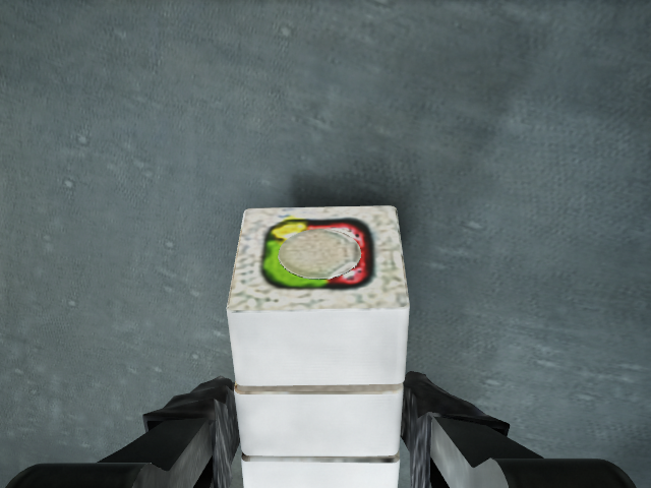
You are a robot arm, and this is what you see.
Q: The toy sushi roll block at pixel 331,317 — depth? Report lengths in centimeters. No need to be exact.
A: Somewhere near 14cm.
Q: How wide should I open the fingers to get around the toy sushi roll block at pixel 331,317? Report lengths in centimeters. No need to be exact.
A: Just about 4cm.
